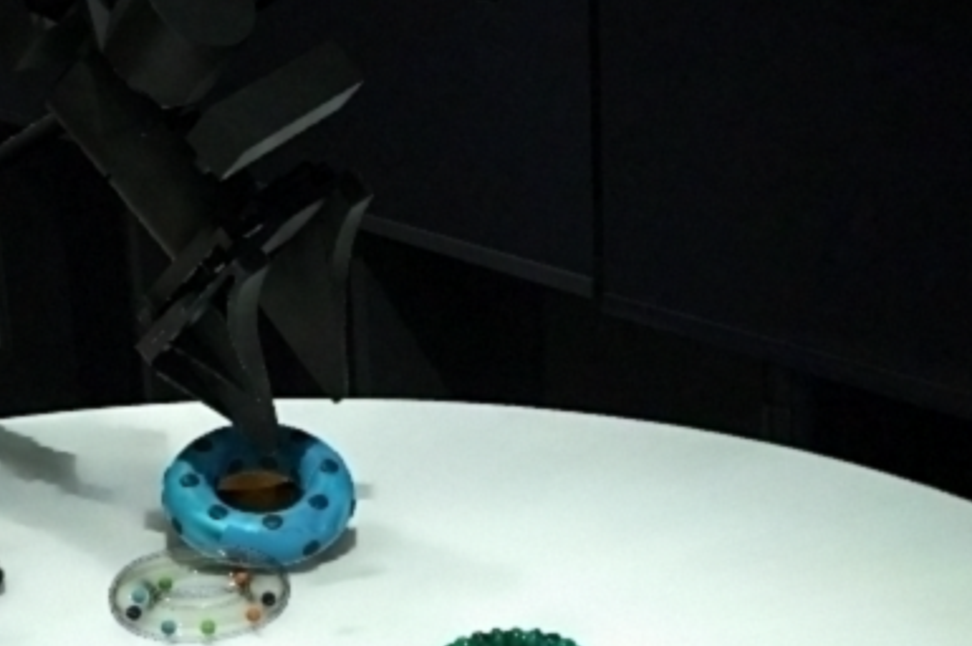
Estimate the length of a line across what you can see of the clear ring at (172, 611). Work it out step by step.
Physical size ≈ 8.2 cm
Edge pixels: (109, 594), (290, 594)
Size in the image = 290 − 109 = 181 px
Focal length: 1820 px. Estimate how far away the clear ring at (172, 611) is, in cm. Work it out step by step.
Depth = focal length × physical size ÷ size in the image = 1820 × 8.2 ÷ 181 = 82.5 cm
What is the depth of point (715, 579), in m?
0.868
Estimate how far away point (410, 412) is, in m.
1.159
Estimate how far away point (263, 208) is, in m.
0.865
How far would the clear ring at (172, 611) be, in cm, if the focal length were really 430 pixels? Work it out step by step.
Depth = focal length × physical size ÷ size in the image = 430 × 8.2 ÷ 181 = 19.5 cm
